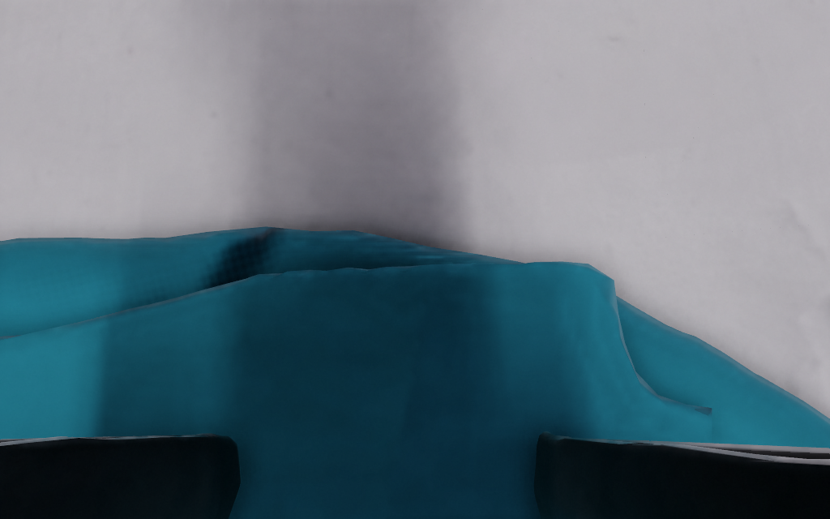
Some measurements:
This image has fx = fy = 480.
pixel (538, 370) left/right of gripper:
right
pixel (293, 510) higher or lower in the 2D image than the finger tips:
lower
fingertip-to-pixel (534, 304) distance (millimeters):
46
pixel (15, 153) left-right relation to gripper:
left
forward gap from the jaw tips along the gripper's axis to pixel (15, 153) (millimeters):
81
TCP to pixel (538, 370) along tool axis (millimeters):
24
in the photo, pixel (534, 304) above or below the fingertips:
above
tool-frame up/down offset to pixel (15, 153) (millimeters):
30 up
